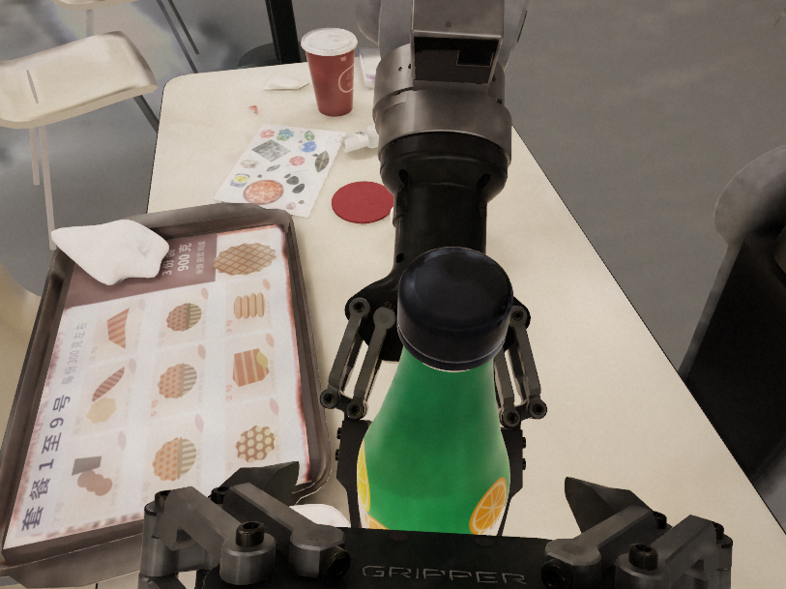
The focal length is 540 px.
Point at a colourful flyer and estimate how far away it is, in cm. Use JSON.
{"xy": [296, 186], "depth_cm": 80.4}
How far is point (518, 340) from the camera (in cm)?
26.1
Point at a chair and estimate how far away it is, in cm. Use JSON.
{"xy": [80, 87], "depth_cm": 160.2}
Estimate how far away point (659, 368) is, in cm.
60.9
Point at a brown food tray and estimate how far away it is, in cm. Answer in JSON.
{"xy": [18, 563], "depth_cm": 44.9}
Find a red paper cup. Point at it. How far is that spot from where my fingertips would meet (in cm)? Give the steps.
Where the fingertips would meet: pixel (431, 463), depth ≈ 22.0 cm
Red paper cup: pixel (331, 81), depth ≈ 88.9 cm
Forward = object depth − fingertip depth = 88.9 − 22.0 = 66.9 cm
Right of the fingertips ≈ -16.1 cm
Down from the fingertips ≈ -37.0 cm
Distance = √(forward² + right² + down²) = √(66.9² + (-16.1)² + (-37.0)²) = 78.1 cm
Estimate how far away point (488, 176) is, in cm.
28.2
